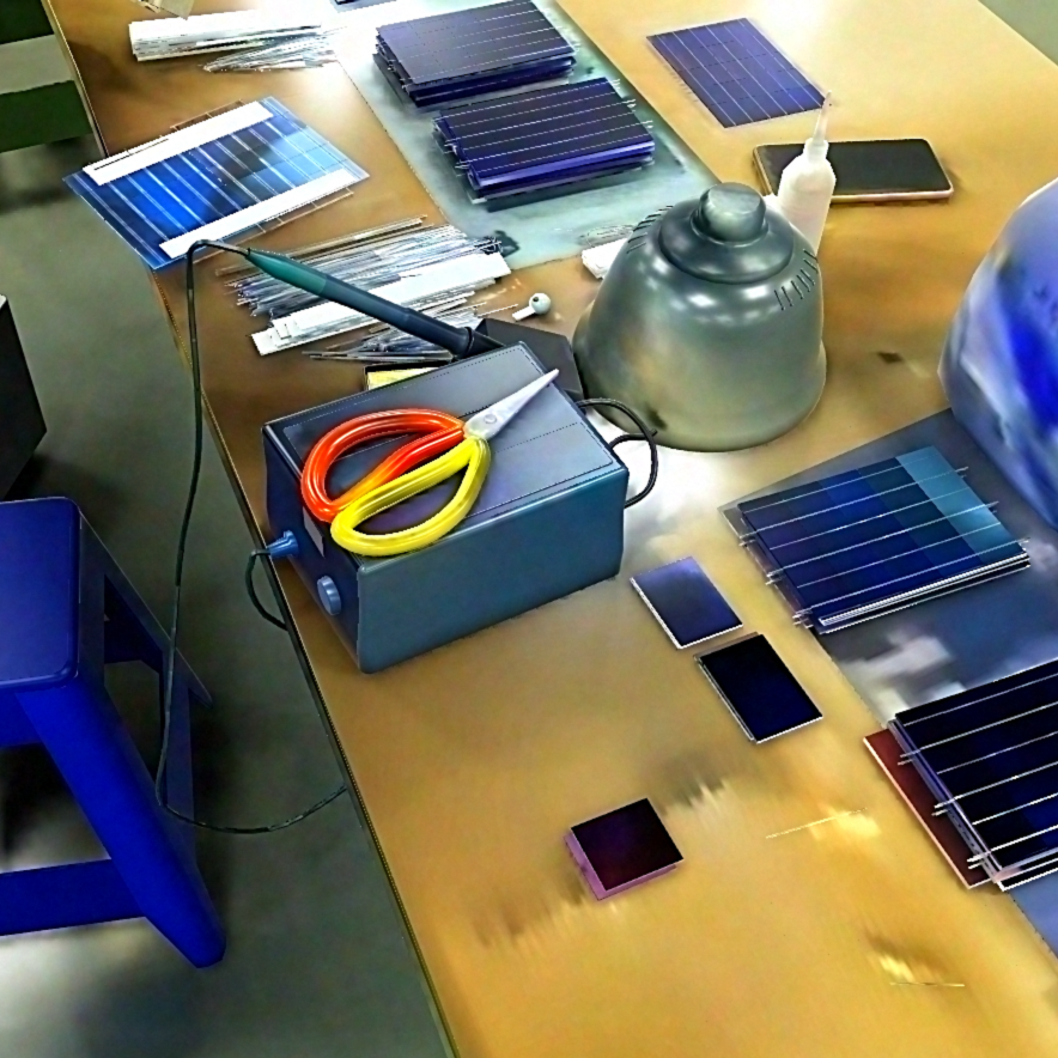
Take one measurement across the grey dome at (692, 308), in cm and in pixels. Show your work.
Real size ≈ 18.5 cm
Opposite edges: (614, 258), (822, 392)
Size in the image = √((822 - 614)² + (392 - 258)²) = 247 px
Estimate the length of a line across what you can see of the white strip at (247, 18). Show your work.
Real size ≈ 18.3 cm
Opposite edges: (133, 31), (320, 11)
Size in the image = √((320 - 133)² + (31 - 11)²) = 188 px
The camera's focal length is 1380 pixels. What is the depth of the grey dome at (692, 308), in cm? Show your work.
Distance from the camera = focal length × real size / size in the image = 1380 × 18.5 / 247 = 103.4 cm
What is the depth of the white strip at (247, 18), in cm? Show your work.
Distance from the camera = focal length × real size / size in the image = 1380 × 18.3 / 188 = 134.3 cm
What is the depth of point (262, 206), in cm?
118.8
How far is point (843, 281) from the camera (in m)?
1.135
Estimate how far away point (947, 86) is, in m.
1.320
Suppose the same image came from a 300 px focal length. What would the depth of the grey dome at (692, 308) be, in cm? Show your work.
Distance from the camera = focal length × real size / size in the image = 300 × 18.5 / 247 = 22.5 cm
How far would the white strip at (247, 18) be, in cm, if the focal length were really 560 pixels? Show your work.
Distance from the camera = focal length × real size / size in the image = 560 × 18.3 / 188 = 54.5 cm
